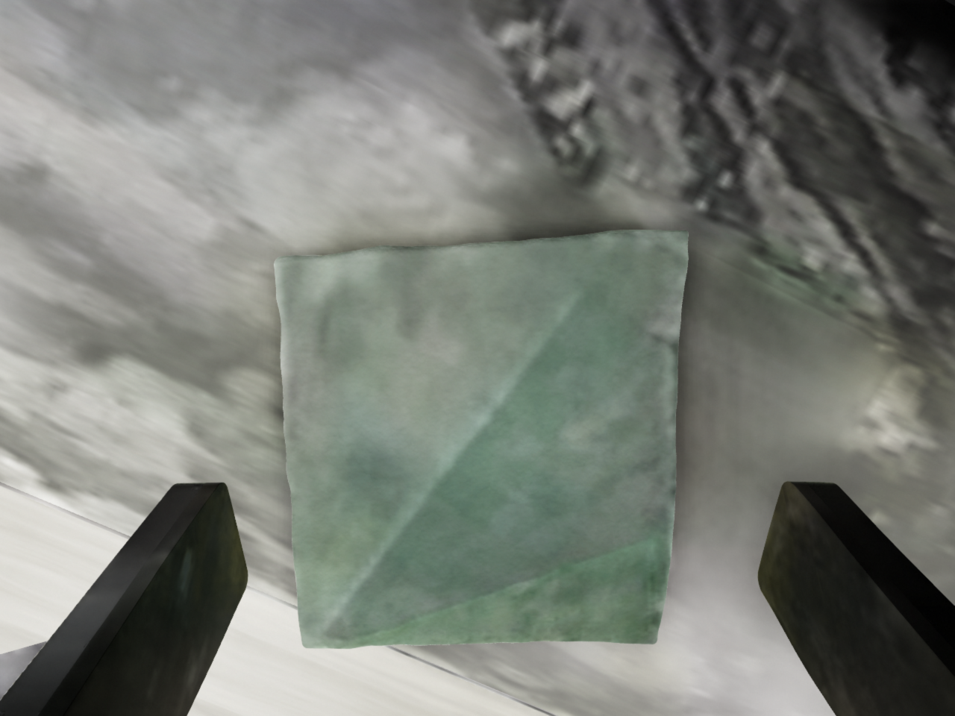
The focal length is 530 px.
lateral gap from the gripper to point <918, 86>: 3 inches to the right
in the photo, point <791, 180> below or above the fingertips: above
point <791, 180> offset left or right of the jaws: 2 inches to the right
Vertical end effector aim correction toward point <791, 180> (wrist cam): up
